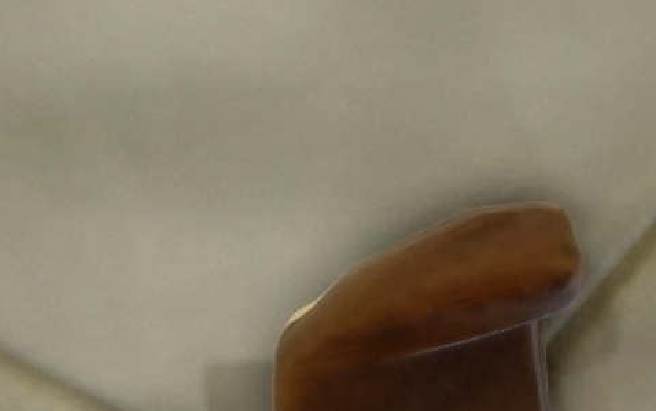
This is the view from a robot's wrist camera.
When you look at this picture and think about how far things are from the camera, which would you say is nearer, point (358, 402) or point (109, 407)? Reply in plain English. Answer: Point (358, 402), by the look of it.
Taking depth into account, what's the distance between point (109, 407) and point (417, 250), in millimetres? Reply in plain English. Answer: It's about 47 mm.
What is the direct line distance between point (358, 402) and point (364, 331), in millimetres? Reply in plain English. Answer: About 7 mm.
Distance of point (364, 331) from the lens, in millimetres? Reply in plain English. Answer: Somewhere near 118 mm.
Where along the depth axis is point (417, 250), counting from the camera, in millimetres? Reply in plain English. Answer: Roughly 121 mm from the viewpoint.
